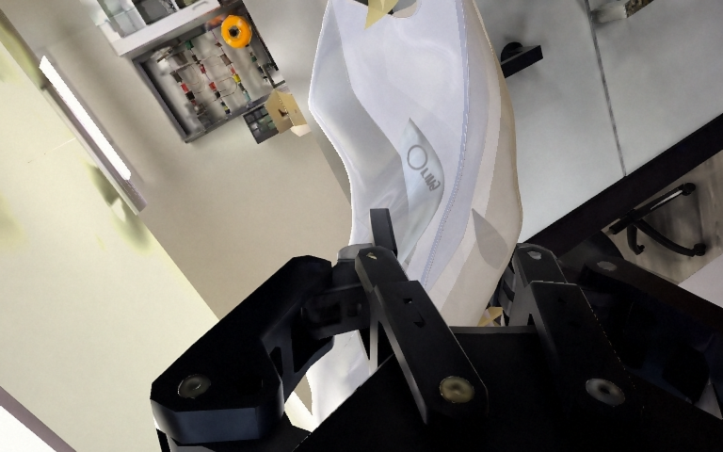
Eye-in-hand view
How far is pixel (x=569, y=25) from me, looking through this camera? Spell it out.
thirty-seven centimetres
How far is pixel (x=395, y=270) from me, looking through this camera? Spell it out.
twelve centimetres
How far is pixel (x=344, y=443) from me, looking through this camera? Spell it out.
seven centimetres
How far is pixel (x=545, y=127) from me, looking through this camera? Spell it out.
thirty-nine centimetres
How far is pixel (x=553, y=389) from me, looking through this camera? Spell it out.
eight centimetres
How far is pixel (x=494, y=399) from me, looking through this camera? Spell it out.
eight centimetres
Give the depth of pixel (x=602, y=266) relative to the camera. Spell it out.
twelve centimetres
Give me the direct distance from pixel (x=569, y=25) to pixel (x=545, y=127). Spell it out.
nine centimetres
